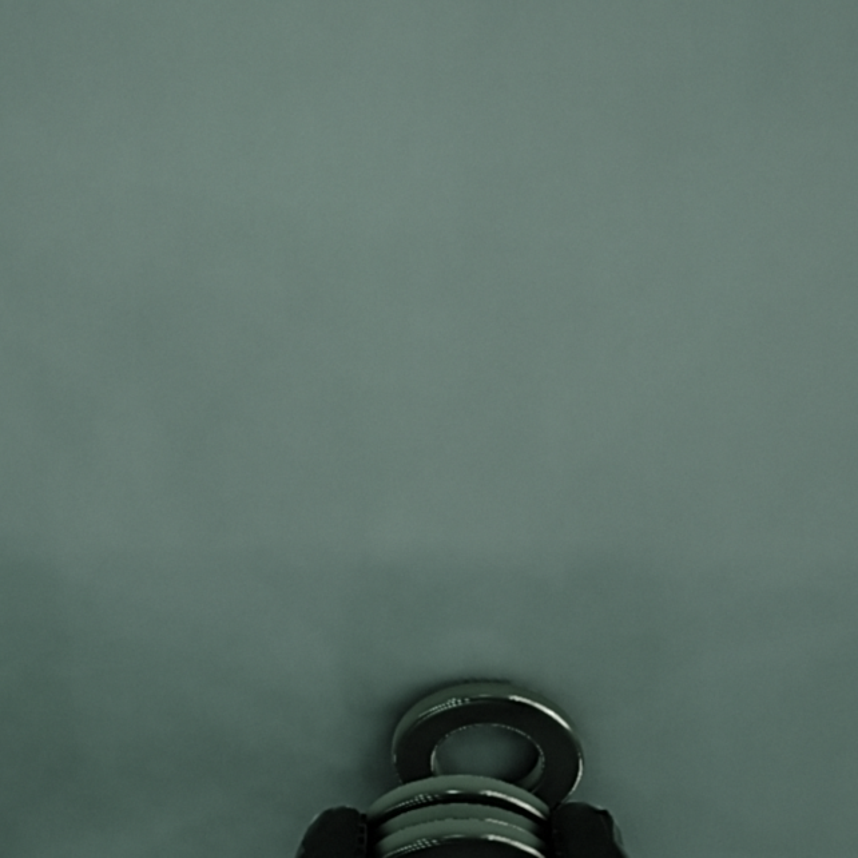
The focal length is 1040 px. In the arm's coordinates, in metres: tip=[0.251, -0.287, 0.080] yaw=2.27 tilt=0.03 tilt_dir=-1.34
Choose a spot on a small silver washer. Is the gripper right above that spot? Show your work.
Small silver washer: pixel (544, 718)
Going straight down, the gripper lands at: (458, 737)
Offset right in the picture ≈ 0.009 m
Offset up in the picture ≈ 0.006 m
Picture right, in the arm's axes = (cos(yaw), sin(yaw)) = (cos(2.27), sin(2.27)) = (-0.644, 0.765)
Picture up, in the arm's axes = (-sin(yaw), cos(yaw)) = (-0.765, -0.644)
Move = offset right · picture right + offset up · picture up = 0.009 · (-0.644, 0.765) + 0.006 · (-0.765, -0.644) = (-0.010, 0.003) m
Goal = tip + move = (0.251, -0.287) + (-0.010, 0.003) = (0.241, -0.284) m
Distance to move = √((-0.010)² + 0.003²) = 0.010 m
Lined up (within 0.02 m)? 0.010 < 0.02, so yes
